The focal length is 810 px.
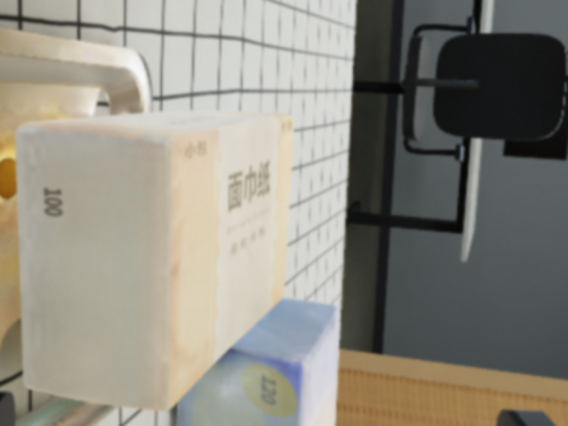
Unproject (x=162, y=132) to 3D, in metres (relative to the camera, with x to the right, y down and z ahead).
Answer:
(-0.037, -0.025, 0.248)

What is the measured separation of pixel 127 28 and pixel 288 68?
0.322 m

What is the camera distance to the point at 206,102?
1.817 ft

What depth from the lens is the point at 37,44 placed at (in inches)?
12.79

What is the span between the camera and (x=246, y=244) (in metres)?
0.320

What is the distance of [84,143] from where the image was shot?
0.247m

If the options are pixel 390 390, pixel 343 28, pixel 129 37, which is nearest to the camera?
pixel 129 37

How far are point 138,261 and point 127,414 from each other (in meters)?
0.252

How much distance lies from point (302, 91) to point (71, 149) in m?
0.562

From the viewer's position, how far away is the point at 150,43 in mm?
462

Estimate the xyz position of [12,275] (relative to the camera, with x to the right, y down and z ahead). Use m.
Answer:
(-0.118, 0.027, 0.349)

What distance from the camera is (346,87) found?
0.996m

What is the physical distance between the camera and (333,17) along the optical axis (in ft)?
2.951

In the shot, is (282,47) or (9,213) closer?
(9,213)

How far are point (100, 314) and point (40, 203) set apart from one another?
4.0 cm

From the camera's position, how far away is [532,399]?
1299mm

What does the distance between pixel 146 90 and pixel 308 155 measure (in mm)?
430

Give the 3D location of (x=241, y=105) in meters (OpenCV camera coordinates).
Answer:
(-0.033, -0.083, 0.624)

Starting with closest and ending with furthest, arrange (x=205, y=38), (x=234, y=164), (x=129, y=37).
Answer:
1. (x=234, y=164)
2. (x=129, y=37)
3. (x=205, y=38)

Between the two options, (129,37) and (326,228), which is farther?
(326,228)

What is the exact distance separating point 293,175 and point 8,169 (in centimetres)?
47.0

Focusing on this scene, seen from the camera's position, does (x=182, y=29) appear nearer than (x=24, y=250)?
No

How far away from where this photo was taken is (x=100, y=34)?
406mm
